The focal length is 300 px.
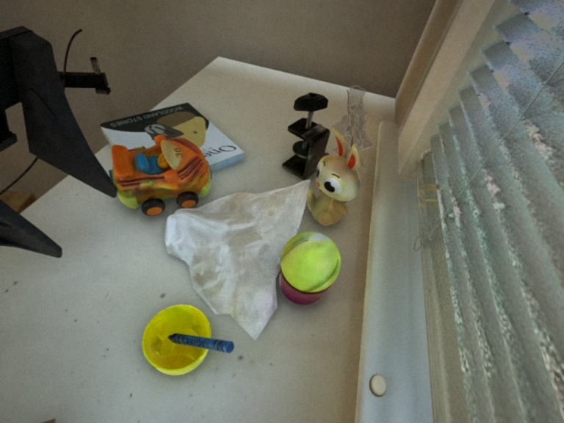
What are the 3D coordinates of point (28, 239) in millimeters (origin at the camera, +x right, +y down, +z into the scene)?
(-173, 19, 204)

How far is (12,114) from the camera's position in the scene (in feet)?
3.697

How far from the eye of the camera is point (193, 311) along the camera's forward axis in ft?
0.929

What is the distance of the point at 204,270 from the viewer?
34.1 cm

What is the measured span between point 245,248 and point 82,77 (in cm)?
54.1

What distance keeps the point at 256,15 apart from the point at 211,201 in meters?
0.523

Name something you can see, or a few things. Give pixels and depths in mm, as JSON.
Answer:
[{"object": "blue cylinder", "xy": [224, 346], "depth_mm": 234}, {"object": "black clamp", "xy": [319, 138], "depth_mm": 436}, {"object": "orange toy car", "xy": [139, 178], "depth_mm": 358}, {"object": "white crumpled sheet", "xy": [223, 265], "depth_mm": 343}, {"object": "beige disc", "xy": [377, 386], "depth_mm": 212}, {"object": "tennis ball", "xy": [303, 252], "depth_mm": 281}]

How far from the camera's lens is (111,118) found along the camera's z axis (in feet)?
3.334

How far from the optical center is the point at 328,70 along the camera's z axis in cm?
73.7

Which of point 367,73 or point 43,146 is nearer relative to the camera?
point 43,146

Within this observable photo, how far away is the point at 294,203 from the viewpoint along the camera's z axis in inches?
14.34

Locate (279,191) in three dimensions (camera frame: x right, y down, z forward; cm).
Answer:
(-0.3, -2.6, 37.9)

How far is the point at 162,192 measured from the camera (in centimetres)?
38.3

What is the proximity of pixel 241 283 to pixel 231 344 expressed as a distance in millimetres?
94

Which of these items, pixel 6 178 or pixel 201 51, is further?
pixel 6 178

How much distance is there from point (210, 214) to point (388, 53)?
1.883 ft

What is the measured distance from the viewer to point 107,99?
96.7 cm

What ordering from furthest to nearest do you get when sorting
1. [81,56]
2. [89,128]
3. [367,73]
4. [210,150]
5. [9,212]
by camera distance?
[89,128], [81,56], [367,73], [210,150], [9,212]
